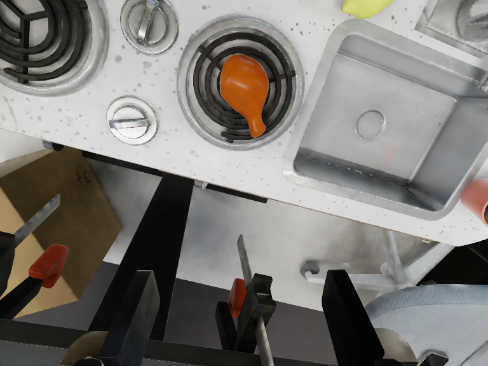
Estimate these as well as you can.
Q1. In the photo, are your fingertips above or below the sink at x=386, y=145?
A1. Below.

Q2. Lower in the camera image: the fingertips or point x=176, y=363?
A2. Point x=176, y=363.

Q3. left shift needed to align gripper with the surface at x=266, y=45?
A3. No.

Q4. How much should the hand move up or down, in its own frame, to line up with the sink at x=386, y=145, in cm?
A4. 4.9 down

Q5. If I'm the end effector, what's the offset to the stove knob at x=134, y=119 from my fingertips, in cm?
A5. 11.1 left, then 2.0 up, then 18.4 forward

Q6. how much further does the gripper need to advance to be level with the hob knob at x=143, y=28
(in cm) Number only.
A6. 18.8

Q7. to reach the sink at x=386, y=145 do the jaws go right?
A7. Yes.

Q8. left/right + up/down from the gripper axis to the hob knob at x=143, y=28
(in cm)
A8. 8.8 left, then 10.1 up

